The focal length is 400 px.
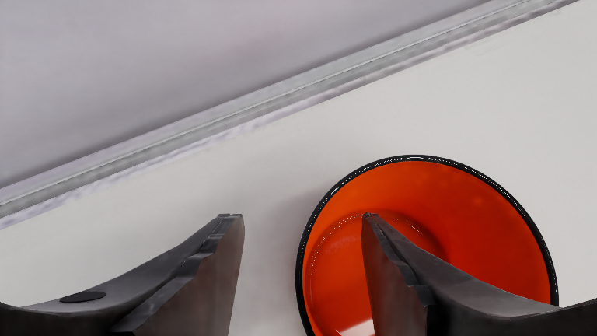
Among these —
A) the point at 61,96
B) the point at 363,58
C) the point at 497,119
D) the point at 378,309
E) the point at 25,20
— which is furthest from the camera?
the point at 363,58

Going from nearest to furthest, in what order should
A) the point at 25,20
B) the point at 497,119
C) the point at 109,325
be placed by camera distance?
the point at 109,325 → the point at 25,20 → the point at 497,119

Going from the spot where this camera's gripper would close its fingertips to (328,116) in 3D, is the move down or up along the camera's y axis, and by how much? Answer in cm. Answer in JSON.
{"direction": "up", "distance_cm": 4.8}

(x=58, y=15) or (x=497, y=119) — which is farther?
(x=497, y=119)

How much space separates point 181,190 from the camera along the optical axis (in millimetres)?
234

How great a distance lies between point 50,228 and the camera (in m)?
0.228

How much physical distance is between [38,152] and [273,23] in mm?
164

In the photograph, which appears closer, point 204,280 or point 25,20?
point 204,280

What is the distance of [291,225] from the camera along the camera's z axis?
0.228 metres

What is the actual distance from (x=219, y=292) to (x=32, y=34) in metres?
0.138

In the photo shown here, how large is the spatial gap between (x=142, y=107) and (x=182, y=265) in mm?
180

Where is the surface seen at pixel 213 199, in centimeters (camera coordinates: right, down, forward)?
(-5.0, 1.8, 23.2)

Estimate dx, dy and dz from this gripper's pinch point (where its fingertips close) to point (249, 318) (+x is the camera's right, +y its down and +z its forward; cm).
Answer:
(-2.8, 6.5, 6.8)

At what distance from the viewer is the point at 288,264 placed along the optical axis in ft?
0.726

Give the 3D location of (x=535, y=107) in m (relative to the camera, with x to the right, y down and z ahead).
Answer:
(0.149, -0.038, 0.249)

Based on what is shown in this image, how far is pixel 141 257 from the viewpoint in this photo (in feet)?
0.730

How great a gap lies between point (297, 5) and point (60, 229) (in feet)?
0.609

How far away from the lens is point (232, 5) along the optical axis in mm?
200

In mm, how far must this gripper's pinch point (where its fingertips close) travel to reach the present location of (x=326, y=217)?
48

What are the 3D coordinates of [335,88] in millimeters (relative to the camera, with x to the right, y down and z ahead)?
(25, -54, 267)

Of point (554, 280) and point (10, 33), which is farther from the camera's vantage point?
point (10, 33)

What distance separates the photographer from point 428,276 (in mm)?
88

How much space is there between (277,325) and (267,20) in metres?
0.167

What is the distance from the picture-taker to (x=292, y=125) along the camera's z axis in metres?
0.246

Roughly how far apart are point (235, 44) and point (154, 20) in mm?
53

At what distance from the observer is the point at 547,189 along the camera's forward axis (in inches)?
9.18

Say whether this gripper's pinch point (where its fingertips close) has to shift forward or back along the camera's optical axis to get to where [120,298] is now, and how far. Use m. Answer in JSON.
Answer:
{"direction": "back", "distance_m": 0.074}
